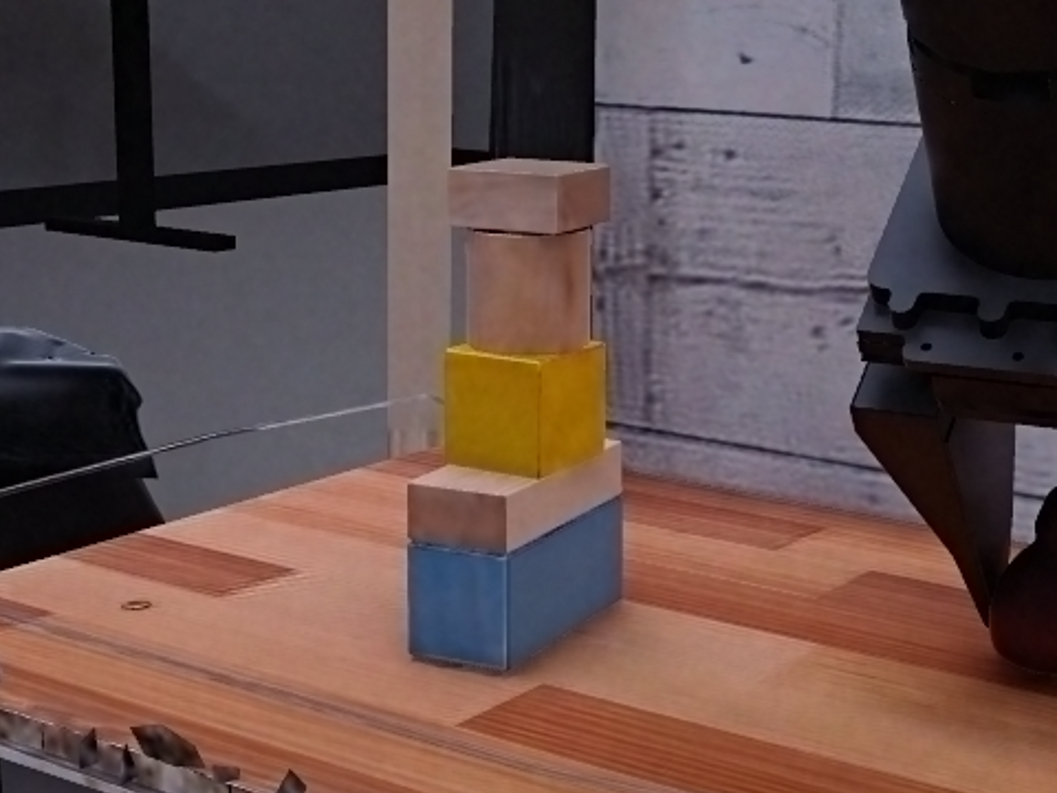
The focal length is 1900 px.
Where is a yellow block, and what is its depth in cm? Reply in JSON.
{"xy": [492, 410], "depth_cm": 46.0}
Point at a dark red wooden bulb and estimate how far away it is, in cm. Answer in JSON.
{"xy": [1055, 584], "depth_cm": 44.7}
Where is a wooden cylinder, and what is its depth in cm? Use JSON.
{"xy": [540, 316], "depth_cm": 45.5}
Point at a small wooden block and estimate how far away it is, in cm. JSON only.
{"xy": [534, 192], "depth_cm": 44.8}
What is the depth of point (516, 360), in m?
0.454
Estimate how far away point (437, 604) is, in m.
0.452
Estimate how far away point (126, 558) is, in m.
0.531
